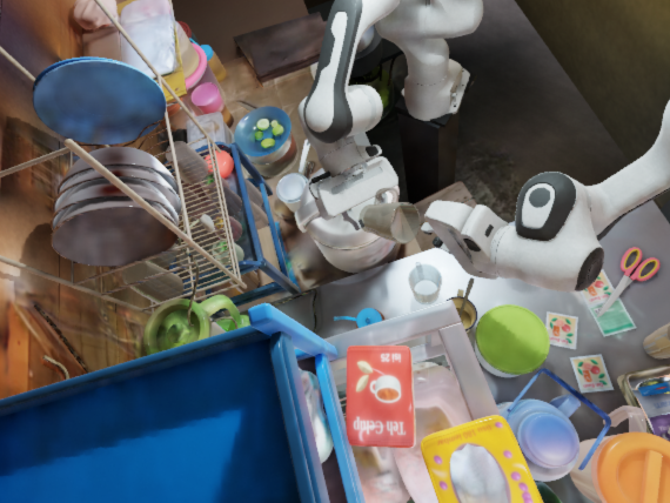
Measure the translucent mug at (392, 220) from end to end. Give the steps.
Physical size ≈ 10.8 cm
Edge pixels: (373, 204), (413, 238)
Apparent size = √((413 - 373)² + (238 - 204)²) = 52 px
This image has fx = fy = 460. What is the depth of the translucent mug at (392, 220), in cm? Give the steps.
Distance = focal length × physical size / apparent size = 460 × 10.8 / 52 = 95.5 cm
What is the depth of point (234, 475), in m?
0.429
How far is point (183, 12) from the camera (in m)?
2.002
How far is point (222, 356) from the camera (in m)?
0.479
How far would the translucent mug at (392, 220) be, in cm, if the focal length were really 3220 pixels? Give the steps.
Distance = focal length × physical size / apparent size = 3220 × 10.8 / 52 = 668.8 cm
